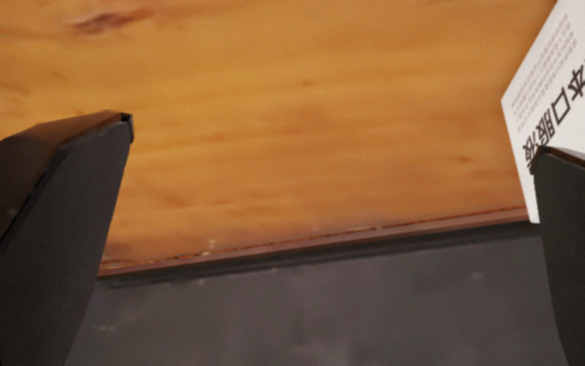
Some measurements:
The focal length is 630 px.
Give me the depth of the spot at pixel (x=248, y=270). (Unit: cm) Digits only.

50.6

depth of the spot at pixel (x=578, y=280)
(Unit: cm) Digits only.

8.9

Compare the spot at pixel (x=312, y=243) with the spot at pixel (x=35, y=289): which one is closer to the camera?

spot at pixel (x=35, y=289)

